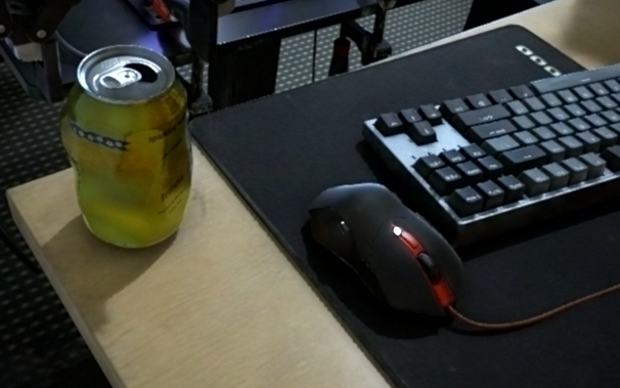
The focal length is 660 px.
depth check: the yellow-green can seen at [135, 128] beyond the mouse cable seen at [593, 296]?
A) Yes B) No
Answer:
B
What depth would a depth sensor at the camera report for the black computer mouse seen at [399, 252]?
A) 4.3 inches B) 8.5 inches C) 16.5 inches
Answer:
C
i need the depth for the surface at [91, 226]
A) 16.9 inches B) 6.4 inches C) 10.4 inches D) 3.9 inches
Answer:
A
